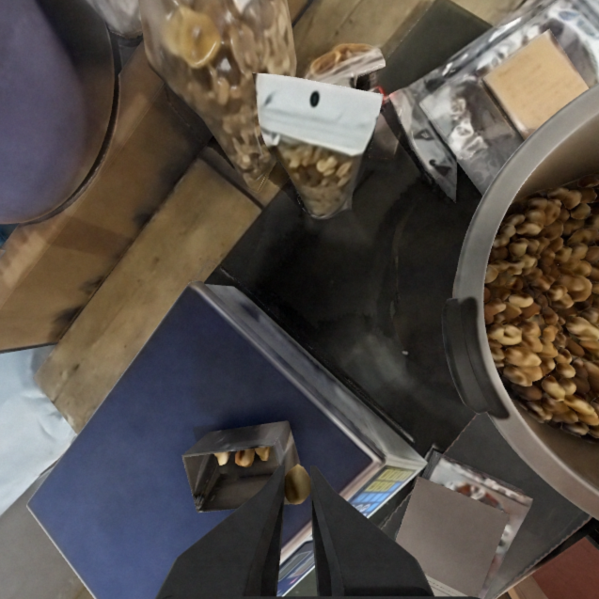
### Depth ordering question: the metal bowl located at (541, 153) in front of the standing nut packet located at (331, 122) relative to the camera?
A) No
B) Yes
B

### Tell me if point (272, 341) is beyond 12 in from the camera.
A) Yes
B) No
B

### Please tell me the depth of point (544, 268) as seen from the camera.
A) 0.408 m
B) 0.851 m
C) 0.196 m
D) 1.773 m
C

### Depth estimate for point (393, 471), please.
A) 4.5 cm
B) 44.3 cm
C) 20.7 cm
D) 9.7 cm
C

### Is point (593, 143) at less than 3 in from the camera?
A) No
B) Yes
A

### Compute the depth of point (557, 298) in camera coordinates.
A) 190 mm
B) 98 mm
A

